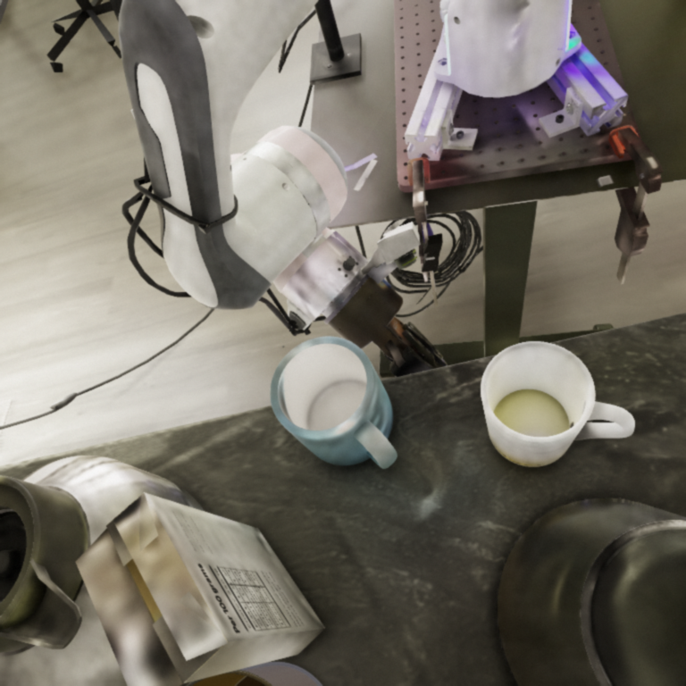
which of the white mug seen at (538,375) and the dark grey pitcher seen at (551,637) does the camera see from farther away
white mug
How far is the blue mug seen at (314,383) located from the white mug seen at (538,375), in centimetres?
18.5
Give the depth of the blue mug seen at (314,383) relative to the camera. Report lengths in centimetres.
45.5
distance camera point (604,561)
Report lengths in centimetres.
22.8
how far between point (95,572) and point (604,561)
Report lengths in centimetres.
25.4
